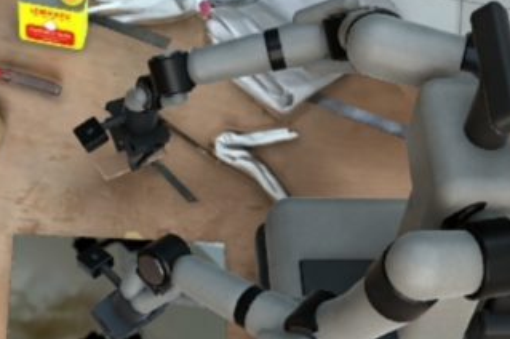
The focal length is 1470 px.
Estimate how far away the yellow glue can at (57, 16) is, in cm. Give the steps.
Physical size ≈ 11.7 cm
Opposite edges: (19, 16), (87, 16)
Size in pixels = 87 - 19 = 68 px
Depth = focal length * physical size / size in pixels = 1470 * 11.7 / 68 = 252.9 cm
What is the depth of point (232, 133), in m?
2.556
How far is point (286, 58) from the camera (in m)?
2.208
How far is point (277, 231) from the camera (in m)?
2.262
